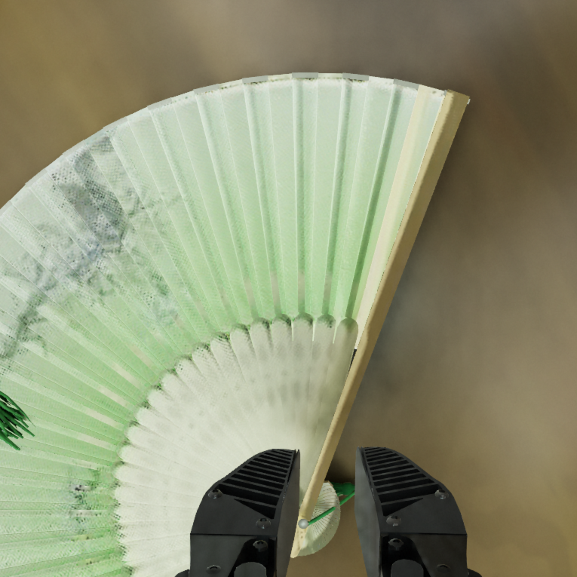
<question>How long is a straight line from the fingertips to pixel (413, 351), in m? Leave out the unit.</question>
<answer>0.090</answer>
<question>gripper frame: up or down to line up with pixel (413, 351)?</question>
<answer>up</answer>
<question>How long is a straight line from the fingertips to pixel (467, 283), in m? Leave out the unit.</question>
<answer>0.117</answer>
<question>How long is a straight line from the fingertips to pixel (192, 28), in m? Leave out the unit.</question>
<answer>0.196</answer>
